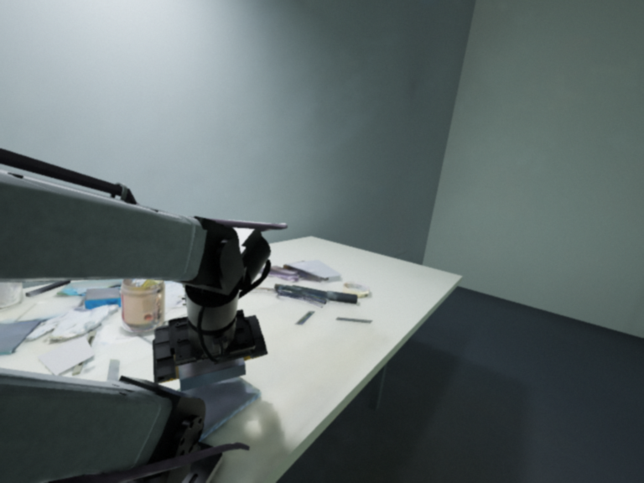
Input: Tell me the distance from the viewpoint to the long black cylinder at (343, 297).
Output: 881 mm
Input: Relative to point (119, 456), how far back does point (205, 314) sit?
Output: 104 mm
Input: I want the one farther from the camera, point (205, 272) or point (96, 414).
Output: point (205, 272)
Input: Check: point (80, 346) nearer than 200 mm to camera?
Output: no
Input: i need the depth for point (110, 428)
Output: 213 mm
